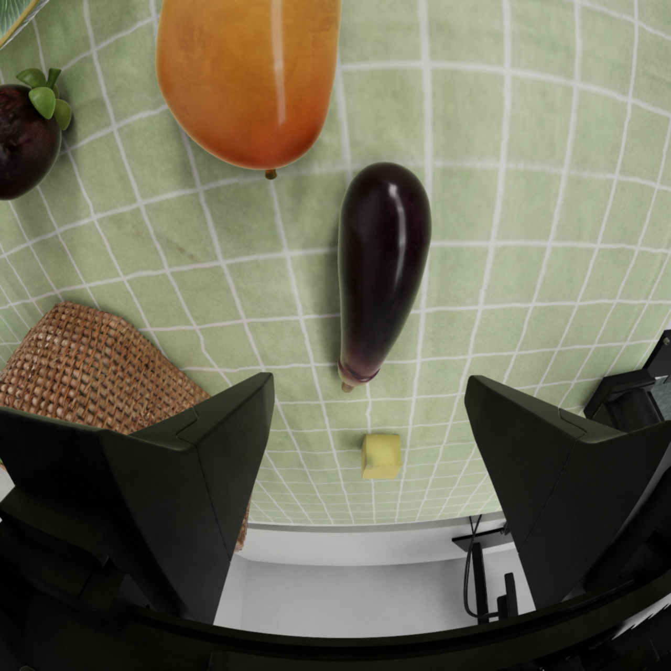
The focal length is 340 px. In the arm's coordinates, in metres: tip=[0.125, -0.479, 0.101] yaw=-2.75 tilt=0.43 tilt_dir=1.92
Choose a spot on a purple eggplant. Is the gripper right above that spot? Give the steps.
Purple eggplant: at (386, 289)
Going straight down, the gripper lands at: (366, 285)
Gap right in the picture ≈ 0.009 m
Gap up in the picture ≈ 0.000 m
Picture right, in the arm's axes = (cos(yaw), sin(yaw)) = (cos(-2.75), sin(-2.75)) = (-0.924, -0.382)
Picture up, in the arm's axes = (-sin(yaw), cos(yaw)) = (0.382, -0.924)
Move = gap right × picture right + gap up × picture up = 0.009 × (-0.924, -0.382) + 0.000 × (0.382, -0.924) = (-0.008, -0.003) m
Goal = tip + move = (0.125, -0.479) + (-0.008, -0.003) = (0.117, -0.482) m
Distance to move = √((-0.008)² + (-0.003)²) = 0.009 m
Lined up (within 0.02 m)? 0.009 < 0.02, so yes
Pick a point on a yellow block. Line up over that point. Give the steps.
Yellow block: at (374, 464)
Going straight down, the gripper lands at: (366, 285)
Gap right in the picture ≈ 0.022 m
Gap up in the picture ≈ -0.205 m
Picture right, in the arm's axes = (cos(yaw), sin(yaw)) = (cos(-2.75), sin(-2.75)) = (-0.924, -0.382)
Picture up, in the arm's axes = (-sin(yaw), cos(yaw)) = (0.382, -0.924)
Move = gap right × picture right + gap up × picture up = 0.022 × (-0.924, -0.382) + (-0.205) × (0.382, -0.924) = (-0.099, 0.181) m
Goal = tip + move = (0.125, -0.479) + (-0.099, 0.181) = (0.026, -0.298) m
Distance to move = √((-0.099)² + 0.181²) = 0.206 m
Lined up already (within 0.02 m)? 0.206 ≥ 0.02, so no
